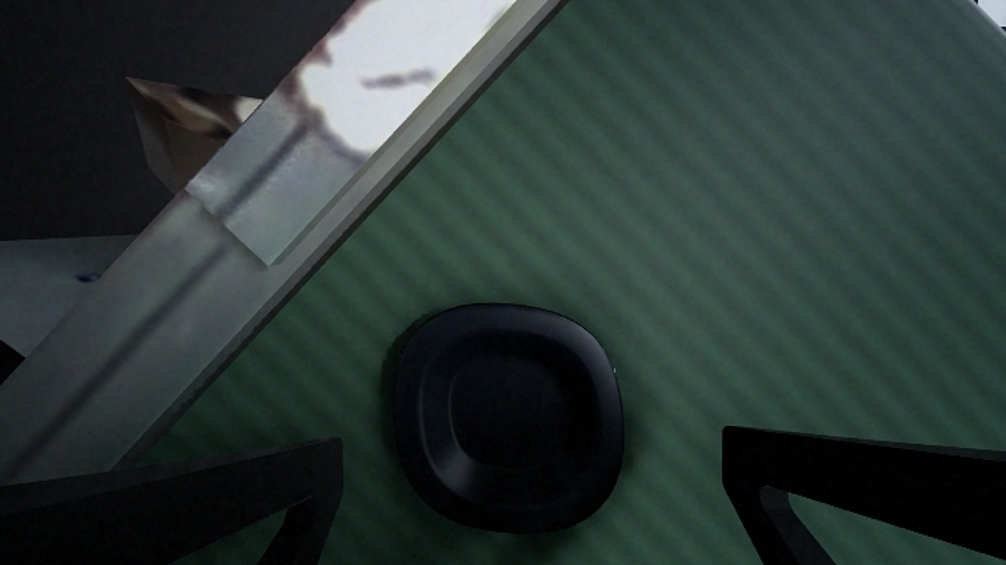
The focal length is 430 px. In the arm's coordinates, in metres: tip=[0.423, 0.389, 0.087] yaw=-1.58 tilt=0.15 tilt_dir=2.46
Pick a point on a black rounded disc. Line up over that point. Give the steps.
Black rounded disc: at (524, 463)
Going straight down, the gripper lands at: (533, 415)
Gap right in the picture ~ -0.003 m
Gap up in the picture ~ -0.014 m
Picture right, in the arm's axes = (cos(yaw), sin(yaw)) = (cos(-1.58), sin(-1.58)) = (-0.009, -1.000)
Picture up, in the arm's axes = (-sin(yaw), cos(yaw)) = (1.000, -0.009)
Move = gap right * picture right + gap up * picture up = -0.003 * (-0.009, -1.000) + (-0.014) * (1.000, -0.009) = (-0.014, 0.003) m
Target = tip + move = (0.423, 0.389) + (-0.014, 0.003) = (0.409, 0.392) m
Distance to move = sqrt((-0.014)**2 + 0.003**2) = 0.014 m
Lined up before the move (within 0.02 m)? 0.014 < 0.02, so yes
